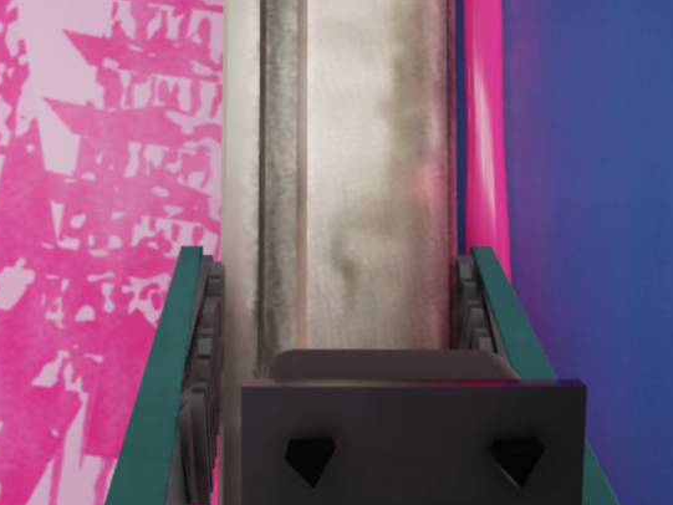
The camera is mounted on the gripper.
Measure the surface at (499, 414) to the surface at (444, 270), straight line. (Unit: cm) about 9.5 centimeters
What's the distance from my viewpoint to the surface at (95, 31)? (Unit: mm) about 357 millimeters
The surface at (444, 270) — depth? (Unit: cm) about 16.4 centimeters
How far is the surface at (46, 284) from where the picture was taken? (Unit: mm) about 349 millimeters
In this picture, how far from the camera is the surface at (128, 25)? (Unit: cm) about 35.8 centimeters
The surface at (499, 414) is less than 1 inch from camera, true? no
